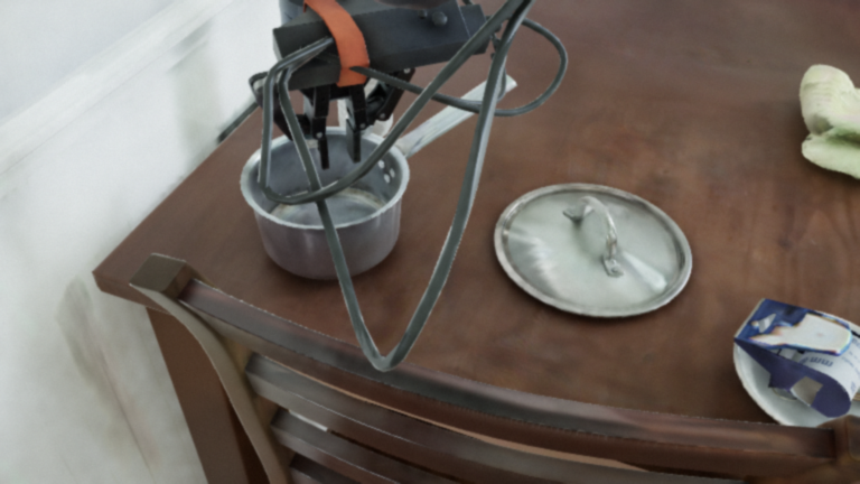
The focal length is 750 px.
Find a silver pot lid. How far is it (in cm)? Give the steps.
Location: (609, 230)
Endpoints: (495, 231), (690, 270)
Size in pixels = sqrt((690 - 495)**2 + (270 - 231)**2) = 199 px
True size ~ 19.0 cm
Distance = focal length * true size / size in pixels = 750 * 19.0 / 199 = 71.6 cm
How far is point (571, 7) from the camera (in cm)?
114.9
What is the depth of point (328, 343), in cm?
42.7
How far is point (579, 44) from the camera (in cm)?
106.3
